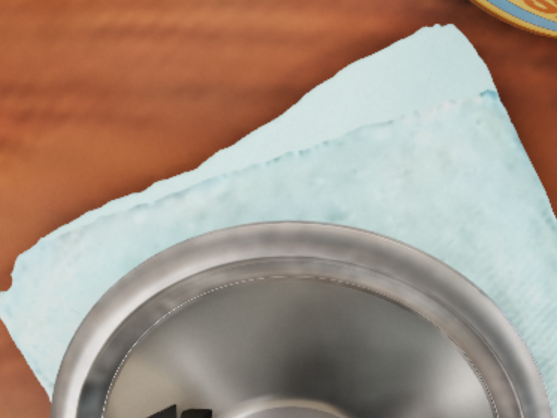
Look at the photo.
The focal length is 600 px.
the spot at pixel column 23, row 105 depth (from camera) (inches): 4
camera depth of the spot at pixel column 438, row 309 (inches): 4
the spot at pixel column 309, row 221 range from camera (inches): 4
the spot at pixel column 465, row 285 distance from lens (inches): 4
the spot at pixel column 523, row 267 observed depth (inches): 4
